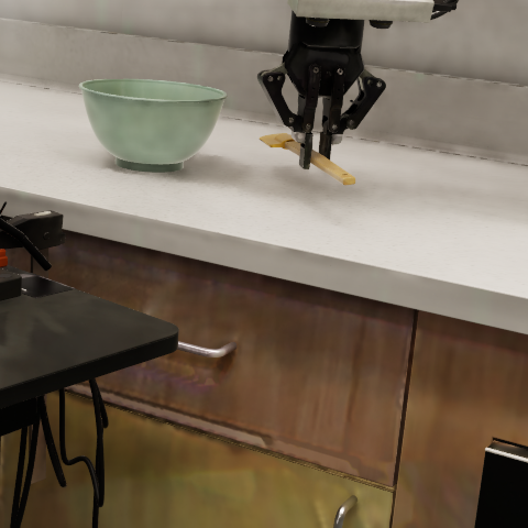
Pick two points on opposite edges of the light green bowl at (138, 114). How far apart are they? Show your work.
True size ≈ 13.8 cm
Opposite edges: (91, 125), (215, 125)
Apparent size = 215 - 91 = 124 px
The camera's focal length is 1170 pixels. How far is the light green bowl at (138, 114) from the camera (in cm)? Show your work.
Distance from the camera = focal length × true size / apparent size = 1170 × 13.8 / 124 = 130.2 cm
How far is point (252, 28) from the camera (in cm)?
171.4
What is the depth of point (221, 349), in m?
1.086
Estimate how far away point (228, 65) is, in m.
1.728
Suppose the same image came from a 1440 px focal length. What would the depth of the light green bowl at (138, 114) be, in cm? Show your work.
Distance from the camera = focal length × true size / apparent size = 1440 × 13.8 / 124 = 160.3 cm
